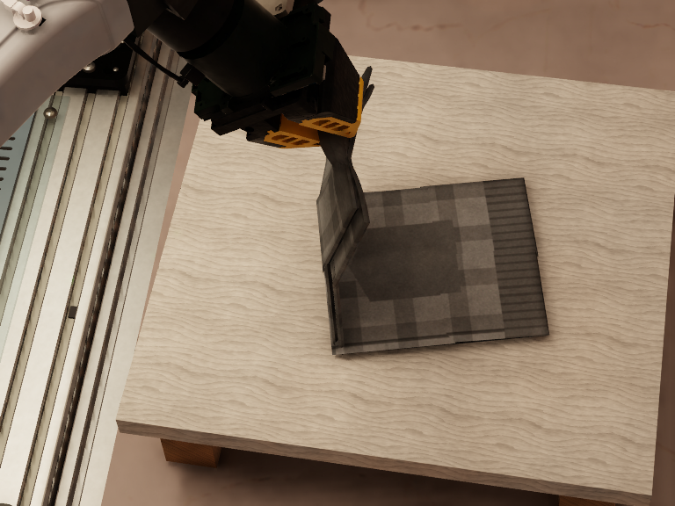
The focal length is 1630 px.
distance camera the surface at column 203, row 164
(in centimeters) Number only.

129

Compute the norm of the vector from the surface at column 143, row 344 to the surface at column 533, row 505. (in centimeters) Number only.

32

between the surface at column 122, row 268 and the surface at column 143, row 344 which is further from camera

surface at column 122, row 268

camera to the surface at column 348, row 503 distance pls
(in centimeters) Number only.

123

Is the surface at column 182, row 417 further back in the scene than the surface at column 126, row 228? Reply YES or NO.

NO.

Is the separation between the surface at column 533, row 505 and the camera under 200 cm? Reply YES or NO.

YES.

